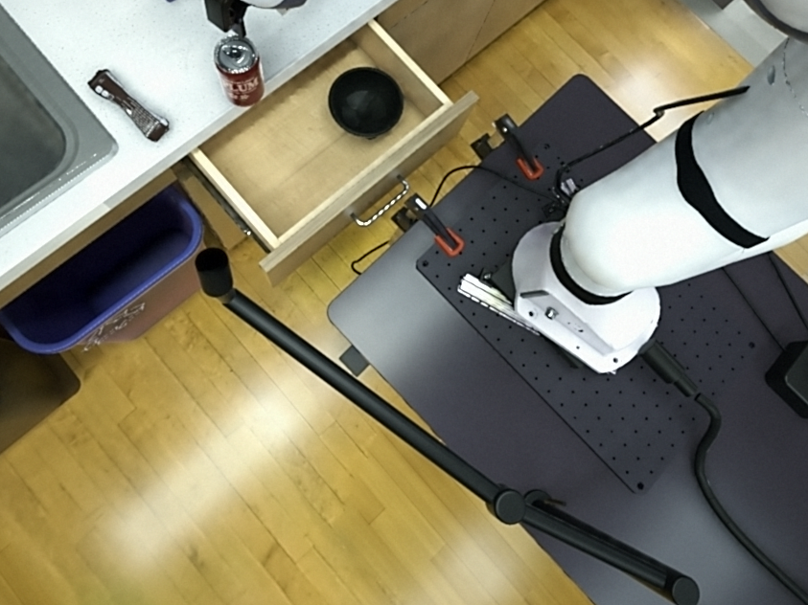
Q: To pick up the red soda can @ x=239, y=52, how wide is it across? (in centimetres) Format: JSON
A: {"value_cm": 5.8}
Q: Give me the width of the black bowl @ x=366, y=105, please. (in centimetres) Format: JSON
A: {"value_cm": 12.3}
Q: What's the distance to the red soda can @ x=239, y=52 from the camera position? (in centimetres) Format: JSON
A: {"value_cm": 77.2}
